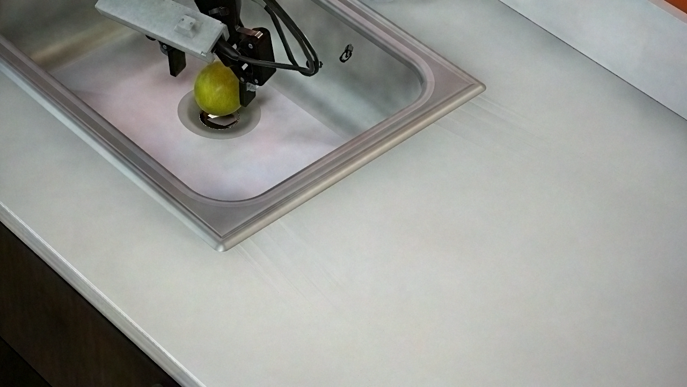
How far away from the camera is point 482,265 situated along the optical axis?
141.7cm

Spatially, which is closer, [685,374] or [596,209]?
[685,374]

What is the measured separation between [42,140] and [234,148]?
0.249 metres

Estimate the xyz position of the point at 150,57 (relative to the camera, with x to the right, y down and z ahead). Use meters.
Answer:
(-0.219, -0.154, 1.760)

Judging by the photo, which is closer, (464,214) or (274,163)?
(464,214)

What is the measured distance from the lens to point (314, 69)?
1.419 metres

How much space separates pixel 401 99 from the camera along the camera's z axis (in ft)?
5.430

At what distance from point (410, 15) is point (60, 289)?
51.1 cm

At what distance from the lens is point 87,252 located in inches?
54.53

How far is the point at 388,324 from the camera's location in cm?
135.5

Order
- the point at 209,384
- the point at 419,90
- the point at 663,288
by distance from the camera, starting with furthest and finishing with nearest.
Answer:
the point at 419,90 > the point at 663,288 > the point at 209,384

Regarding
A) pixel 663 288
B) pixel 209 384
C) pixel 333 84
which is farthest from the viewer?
pixel 333 84

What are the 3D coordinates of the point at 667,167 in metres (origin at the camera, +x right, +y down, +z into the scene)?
(0.321, -0.025, 1.537)

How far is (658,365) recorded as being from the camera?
53.09 inches

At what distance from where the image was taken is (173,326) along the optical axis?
1332 millimetres

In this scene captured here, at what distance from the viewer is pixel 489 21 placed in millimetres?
1684

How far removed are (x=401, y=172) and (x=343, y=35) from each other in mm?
244

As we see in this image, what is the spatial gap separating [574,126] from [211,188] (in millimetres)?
379

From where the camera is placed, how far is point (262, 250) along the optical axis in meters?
1.406

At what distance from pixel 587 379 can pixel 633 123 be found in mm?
352

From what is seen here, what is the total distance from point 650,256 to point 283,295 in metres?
0.348

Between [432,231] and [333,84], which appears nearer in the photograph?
[432,231]

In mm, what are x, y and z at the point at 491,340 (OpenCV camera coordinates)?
(129, 128, 1352)
